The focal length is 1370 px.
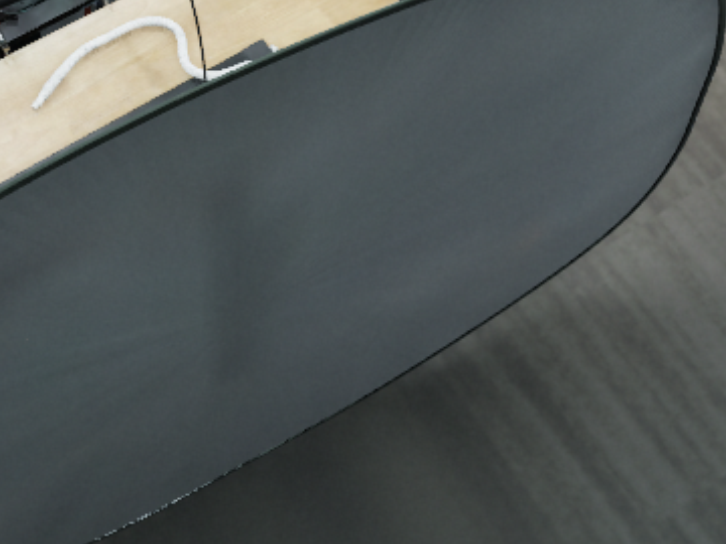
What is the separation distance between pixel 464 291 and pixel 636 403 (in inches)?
23.41

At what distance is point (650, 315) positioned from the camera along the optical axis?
329.8cm

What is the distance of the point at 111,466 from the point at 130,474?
0.11 meters

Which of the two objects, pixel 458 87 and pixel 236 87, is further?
pixel 458 87

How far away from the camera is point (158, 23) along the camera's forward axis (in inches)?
104.20

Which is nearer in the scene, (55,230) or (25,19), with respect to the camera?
(55,230)

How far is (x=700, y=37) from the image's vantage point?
7.791 ft

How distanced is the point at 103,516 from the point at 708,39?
4.957ft

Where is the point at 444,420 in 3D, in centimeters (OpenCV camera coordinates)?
(18.6, 33.7, 314.2)

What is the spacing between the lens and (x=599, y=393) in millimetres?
3201

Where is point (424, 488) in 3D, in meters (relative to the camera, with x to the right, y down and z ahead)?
(0.136, 0.482, 3.070)

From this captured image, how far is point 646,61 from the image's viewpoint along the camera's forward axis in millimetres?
2328

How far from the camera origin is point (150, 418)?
246.0 centimetres

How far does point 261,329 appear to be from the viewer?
2.39 metres

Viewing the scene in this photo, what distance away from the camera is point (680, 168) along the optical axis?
3480 mm

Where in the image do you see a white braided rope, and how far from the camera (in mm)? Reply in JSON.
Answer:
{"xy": [57, 73], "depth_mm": 2575}

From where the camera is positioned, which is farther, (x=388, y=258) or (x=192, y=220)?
(x=388, y=258)

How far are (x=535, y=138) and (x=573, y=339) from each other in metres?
1.01
